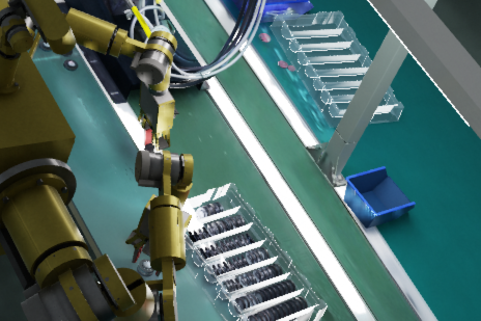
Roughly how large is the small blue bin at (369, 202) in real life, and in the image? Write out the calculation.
Real size ≈ 14.3 cm
Edges: (356, 173), (393, 220)
Apparent size = √((393 − 356)² + (220 − 173)²) = 60 px
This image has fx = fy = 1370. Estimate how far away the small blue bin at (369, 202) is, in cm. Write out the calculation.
Distance from the camera = focal length × real size ÷ apparent size = 1370 × 14.3 ÷ 60 = 326.5 cm
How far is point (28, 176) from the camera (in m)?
2.237
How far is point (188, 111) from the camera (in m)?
3.348
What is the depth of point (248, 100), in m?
3.447
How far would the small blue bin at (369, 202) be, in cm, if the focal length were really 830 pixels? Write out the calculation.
Distance from the camera = focal length × real size ÷ apparent size = 830 × 14.3 ÷ 60 = 197.8 cm
